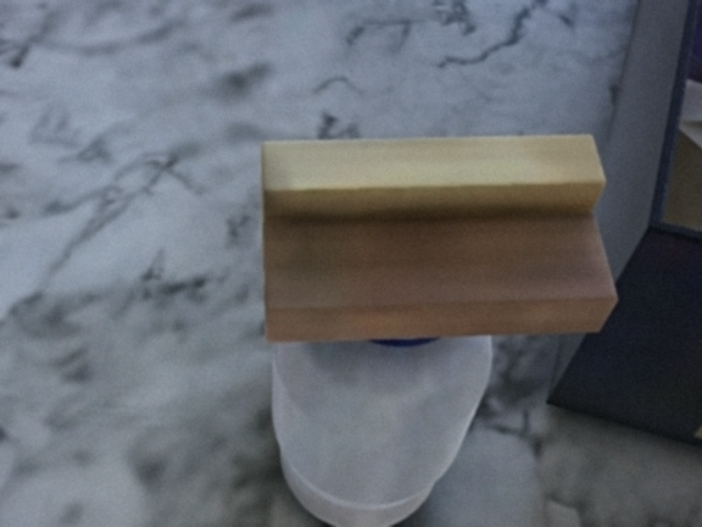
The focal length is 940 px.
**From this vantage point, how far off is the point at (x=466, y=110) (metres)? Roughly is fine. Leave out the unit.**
0.44

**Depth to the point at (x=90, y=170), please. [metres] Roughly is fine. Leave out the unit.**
0.40

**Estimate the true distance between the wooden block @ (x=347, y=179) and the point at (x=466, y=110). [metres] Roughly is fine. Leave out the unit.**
0.24

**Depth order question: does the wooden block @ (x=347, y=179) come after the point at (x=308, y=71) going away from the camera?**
No.

